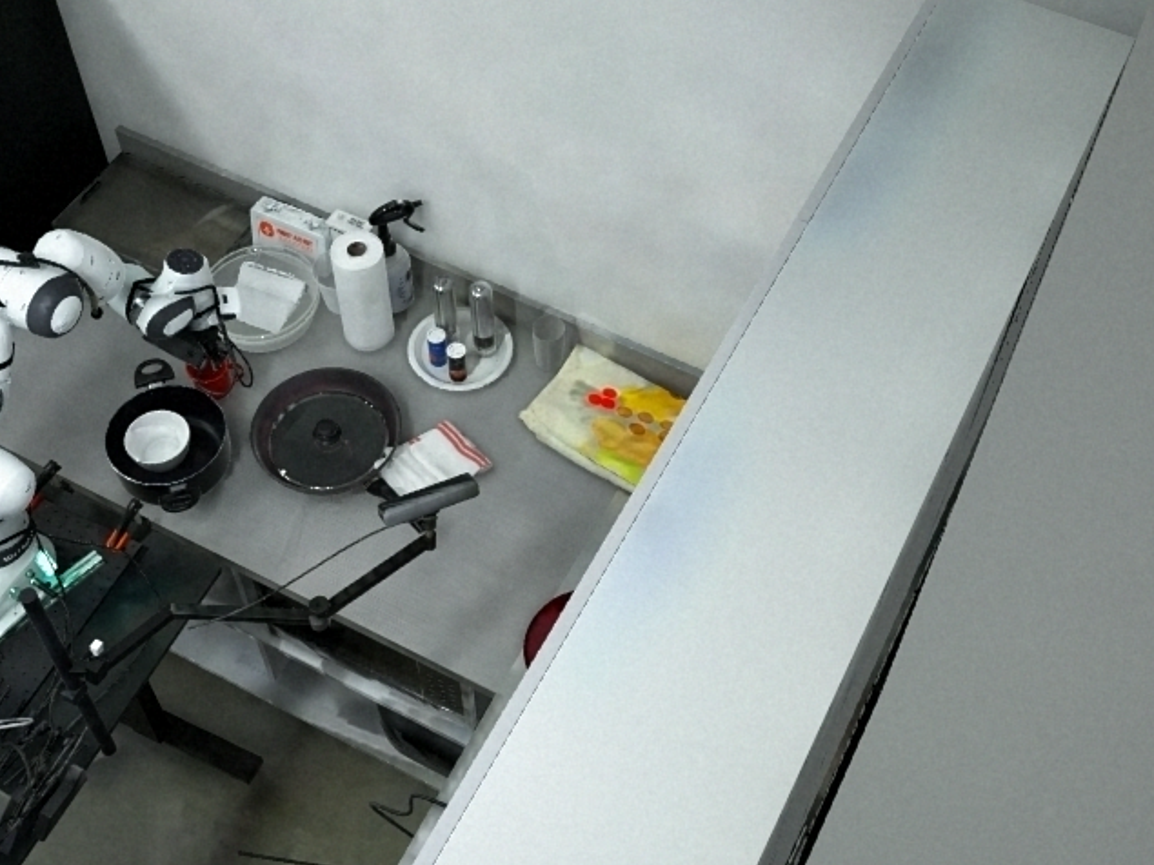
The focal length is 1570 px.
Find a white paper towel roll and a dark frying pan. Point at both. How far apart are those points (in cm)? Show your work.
White paper towel roll: pixel (371, 298), depth ≈ 329.9 cm
Dark frying pan: pixel (264, 424), depth ≈ 329.3 cm
Offset across the image ≈ 34.7 cm
Depth offset = 329.9 - 329.3 = 0.6 cm
Total distance = √(offset across the image² + depth offset²) = √(34.7² + 0.6²) = 34.7 cm
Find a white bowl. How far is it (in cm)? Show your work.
Position in the image: (153, 431)
Edge pixels: (136, 463), (181, 418)
Span in pixels = √((181 - 136)² + (463 - 418)²) = 64 px
True span ≈ 13.6 cm
Distance = focal length × true span / span in pixels = 1570 × 13.6 / 64 = 333.6 cm
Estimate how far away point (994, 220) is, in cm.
199.5
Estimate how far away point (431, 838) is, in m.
1.506
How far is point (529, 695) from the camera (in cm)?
159.6
